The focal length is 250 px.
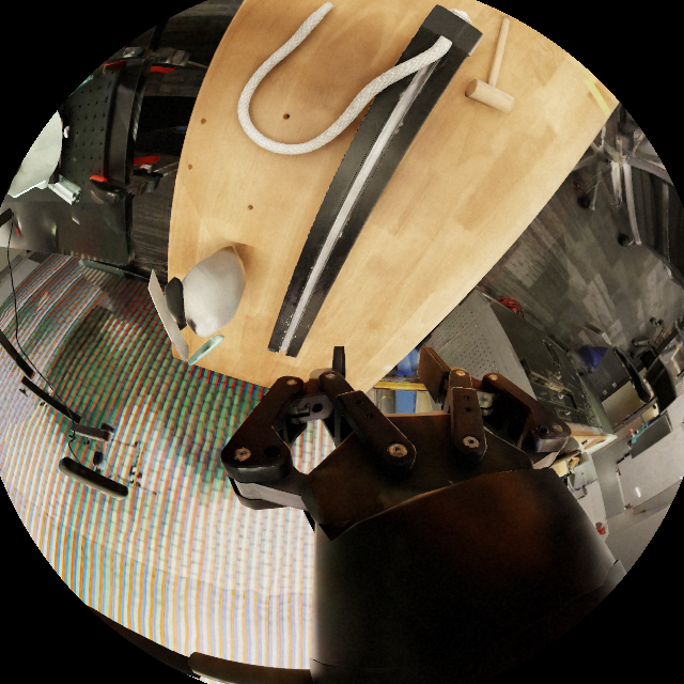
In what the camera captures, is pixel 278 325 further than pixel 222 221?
Yes

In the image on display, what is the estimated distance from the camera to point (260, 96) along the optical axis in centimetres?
22.1

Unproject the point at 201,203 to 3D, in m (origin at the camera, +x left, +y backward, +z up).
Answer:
(0.239, -0.340, 0.235)

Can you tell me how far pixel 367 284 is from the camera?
474 millimetres

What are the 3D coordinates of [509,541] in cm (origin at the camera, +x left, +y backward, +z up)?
(-2.6, -2.4, -3.0)

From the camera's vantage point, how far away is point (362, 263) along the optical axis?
43.9cm

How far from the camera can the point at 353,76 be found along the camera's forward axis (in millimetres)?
204

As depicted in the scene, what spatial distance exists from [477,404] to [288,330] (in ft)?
1.454

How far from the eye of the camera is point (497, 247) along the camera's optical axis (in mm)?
394

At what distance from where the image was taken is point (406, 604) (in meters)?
0.022

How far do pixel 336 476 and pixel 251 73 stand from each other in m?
0.446

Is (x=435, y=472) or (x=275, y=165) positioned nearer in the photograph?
(x=435, y=472)

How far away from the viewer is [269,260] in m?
0.433

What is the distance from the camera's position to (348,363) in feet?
2.157

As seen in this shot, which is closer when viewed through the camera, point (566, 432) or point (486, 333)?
point (566, 432)

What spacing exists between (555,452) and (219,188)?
48.3 centimetres

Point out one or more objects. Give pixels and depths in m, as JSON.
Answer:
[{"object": "long black beam", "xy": [416, 99], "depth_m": 0.193}, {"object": "rounded white headgear", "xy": [215, 280], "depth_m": 0.323}, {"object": "wooden mallet", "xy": [472, 89], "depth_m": 0.183}, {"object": "chair", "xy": [575, 187], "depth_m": 0.727}, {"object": "white rope", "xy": [343, 120], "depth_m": 0.223}]

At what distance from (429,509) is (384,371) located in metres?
0.656
